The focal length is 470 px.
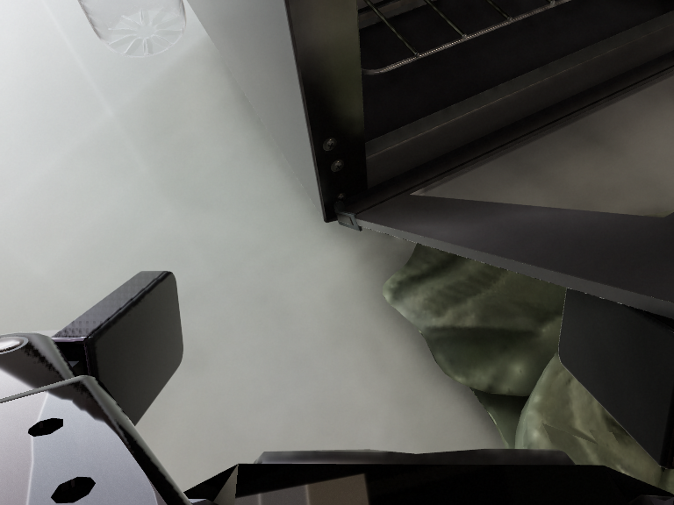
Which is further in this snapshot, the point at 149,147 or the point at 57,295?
the point at 149,147

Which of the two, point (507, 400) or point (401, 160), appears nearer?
point (507, 400)

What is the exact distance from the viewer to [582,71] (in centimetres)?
25.7

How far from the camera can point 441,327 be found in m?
0.198

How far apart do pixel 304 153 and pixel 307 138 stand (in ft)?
0.051

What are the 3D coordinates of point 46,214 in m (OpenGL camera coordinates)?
(-0.166, 0.022, -0.270)

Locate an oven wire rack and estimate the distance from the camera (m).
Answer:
[491,2], 0.213 m

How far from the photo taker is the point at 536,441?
163 mm

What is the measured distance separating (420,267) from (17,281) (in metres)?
0.209

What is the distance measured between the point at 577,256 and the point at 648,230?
15mm

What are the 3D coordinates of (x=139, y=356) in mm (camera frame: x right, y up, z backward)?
(-35, -18, -84)

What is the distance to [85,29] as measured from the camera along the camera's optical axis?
34.9 centimetres

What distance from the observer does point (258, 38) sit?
7.53 inches

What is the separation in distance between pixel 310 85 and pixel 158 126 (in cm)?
16.0

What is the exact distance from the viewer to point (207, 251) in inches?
10.06

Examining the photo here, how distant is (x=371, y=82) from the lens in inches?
10.95

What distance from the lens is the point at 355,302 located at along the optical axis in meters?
0.239

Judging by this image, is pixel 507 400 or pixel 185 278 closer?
pixel 507 400
